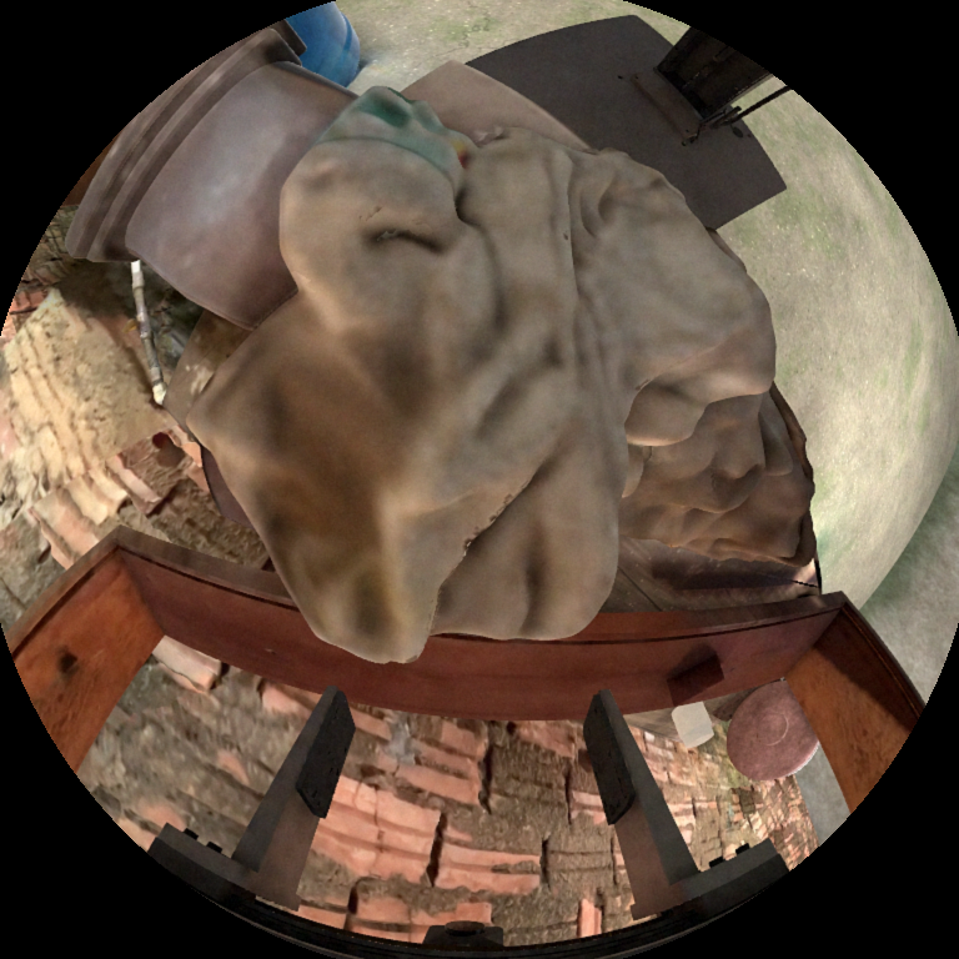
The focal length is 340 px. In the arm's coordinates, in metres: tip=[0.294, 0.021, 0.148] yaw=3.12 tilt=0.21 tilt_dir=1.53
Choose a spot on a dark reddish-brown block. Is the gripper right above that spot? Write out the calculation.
Dark reddish-brown block: at (711, 671)
Spot straight below the gripper: (472, 572)
Offset right in the picture ~ 0.182 m
Offset up in the picture ~ -0.094 m
Picture right, in the arm's axes = (cos(yaw), sin(yaw)) = (cos(3.12), sin(3.12)) = (-1.000, 0.022)
Picture up, in the arm's axes = (-sin(yaw), cos(yaw)) = (-0.022, -1.000)
Move = offset right * picture right + offset up * picture up = 0.182 * (-1.000, 0.022) + (-0.094) * (-0.022, -1.000) = (-0.180, 0.098) m
Target = tip + move = (0.294, 0.021) + (-0.180, 0.098) = (0.114, 0.119) m
Distance to move = sqrt((-0.180)**2 + 0.098**2) = 0.205 m
Lined up (within 0.02 m)? 0.205 >= 0.02, so no
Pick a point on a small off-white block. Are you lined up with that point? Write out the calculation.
Small off-white block: at (689, 714)
Spot straight below the gripper: (472, 572)
Offset right in the picture ~ 0.247 m
Offset up in the picture ~ -0.245 m
Picture right, in the arm's axes = (cos(yaw), sin(yaw)) = (cos(3.12), sin(3.12)) = (-1.000, 0.022)
Picture up, in the arm's axes = (-sin(yaw), cos(yaw)) = (-0.022, -1.000)
Move = offset right * picture right + offset up * picture up = 0.247 * (-1.000, 0.022) + (-0.245) * (-0.022, -1.000) = (-0.242, 0.250) m
Target = tip + move = (0.294, 0.021) + (-0.242, 0.250) = (0.052, 0.271) m
Distance to move = sqrt((-0.242)**2 + 0.250**2) = 0.348 m
Lined up (within 0.02 m)? 0.348 >= 0.02, so no
